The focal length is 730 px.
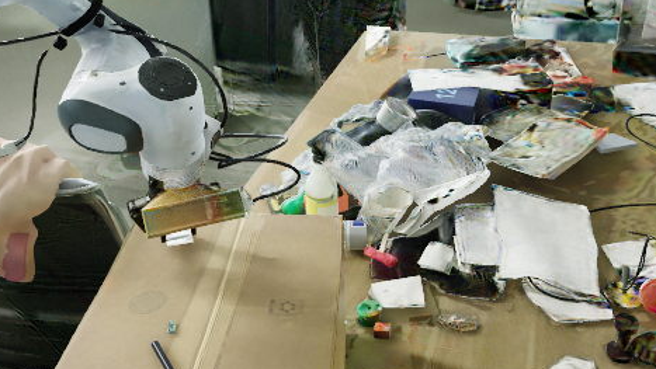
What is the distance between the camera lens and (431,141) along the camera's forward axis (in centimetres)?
165.9

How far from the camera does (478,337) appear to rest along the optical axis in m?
1.308

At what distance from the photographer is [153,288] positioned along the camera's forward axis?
1063 millimetres

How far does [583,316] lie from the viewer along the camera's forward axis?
132.9 centimetres

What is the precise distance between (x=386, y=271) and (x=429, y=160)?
0.319 metres

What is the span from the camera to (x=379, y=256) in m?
1.476

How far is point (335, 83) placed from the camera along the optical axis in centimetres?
230.8

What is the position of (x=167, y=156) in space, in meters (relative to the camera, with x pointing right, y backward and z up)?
(-0.204, -0.925, 0.036)

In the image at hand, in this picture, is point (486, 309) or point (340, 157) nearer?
point (486, 309)

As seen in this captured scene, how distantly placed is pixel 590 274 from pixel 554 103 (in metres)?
0.760

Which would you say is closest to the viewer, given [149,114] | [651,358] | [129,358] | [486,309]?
[149,114]

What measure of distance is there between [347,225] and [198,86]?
2.296 ft

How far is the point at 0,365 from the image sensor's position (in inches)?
61.09

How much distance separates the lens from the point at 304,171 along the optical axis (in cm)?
165.1

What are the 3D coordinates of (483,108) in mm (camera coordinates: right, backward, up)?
(419, -1965, 204)

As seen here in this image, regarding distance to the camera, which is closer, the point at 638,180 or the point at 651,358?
the point at 651,358

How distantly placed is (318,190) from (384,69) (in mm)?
970

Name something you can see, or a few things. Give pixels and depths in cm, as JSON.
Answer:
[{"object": "flat rectangular packet", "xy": [544, 145], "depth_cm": 174.0}, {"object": "tape roll", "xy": [389, 121], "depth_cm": 172.5}, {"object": "crumpled plastic bag", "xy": [427, 167], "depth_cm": 163.3}, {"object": "small white paper card", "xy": [382, 293], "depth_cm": 139.0}, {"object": "white curved packaging", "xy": [423, 199], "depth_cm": 155.4}]
